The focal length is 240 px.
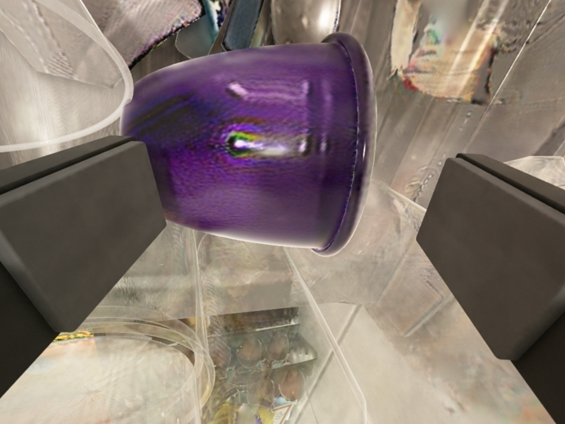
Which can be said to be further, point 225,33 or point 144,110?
point 225,33

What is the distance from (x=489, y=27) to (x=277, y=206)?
0.190 m

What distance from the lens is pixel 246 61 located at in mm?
78

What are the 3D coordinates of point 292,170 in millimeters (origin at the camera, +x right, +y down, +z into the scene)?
(3, -13, 74)

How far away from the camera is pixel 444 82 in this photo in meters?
0.164

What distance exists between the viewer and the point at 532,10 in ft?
0.474

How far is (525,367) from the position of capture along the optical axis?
0.040 metres

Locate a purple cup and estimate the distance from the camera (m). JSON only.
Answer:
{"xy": [272, 116], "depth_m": 0.072}

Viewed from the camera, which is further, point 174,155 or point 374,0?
point 374,0

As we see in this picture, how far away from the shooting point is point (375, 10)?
0.425 ft

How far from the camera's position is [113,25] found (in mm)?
88

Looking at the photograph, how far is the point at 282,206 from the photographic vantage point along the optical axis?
0.260 ft

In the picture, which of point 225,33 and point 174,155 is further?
point 225,33

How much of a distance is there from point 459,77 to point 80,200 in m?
0.218

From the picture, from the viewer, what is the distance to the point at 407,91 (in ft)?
0.528

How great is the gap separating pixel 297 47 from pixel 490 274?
87mm

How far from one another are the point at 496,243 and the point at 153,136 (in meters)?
0.092

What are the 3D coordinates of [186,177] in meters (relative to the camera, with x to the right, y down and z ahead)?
(-0.031, -0.011, 0.077)
